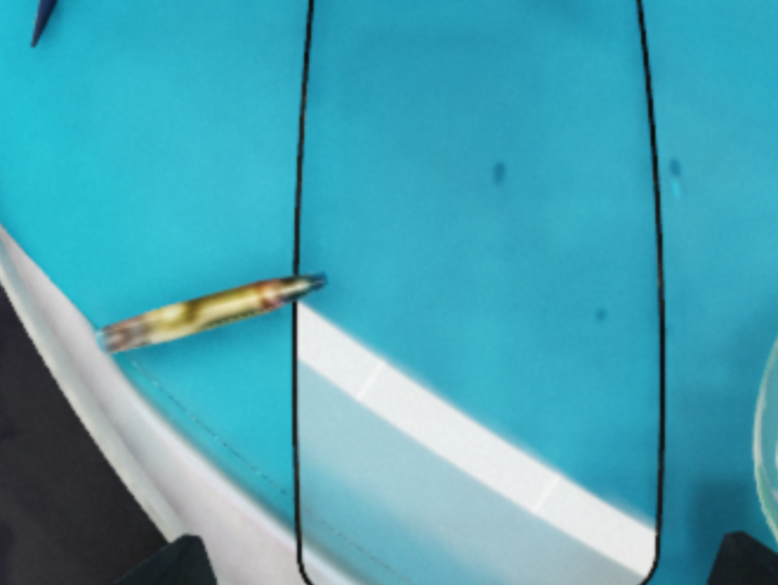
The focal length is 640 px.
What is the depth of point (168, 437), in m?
0.117
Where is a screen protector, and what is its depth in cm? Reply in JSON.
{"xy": [512, 357], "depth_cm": 11.7}
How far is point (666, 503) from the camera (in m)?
0.114
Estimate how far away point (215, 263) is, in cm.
12.2
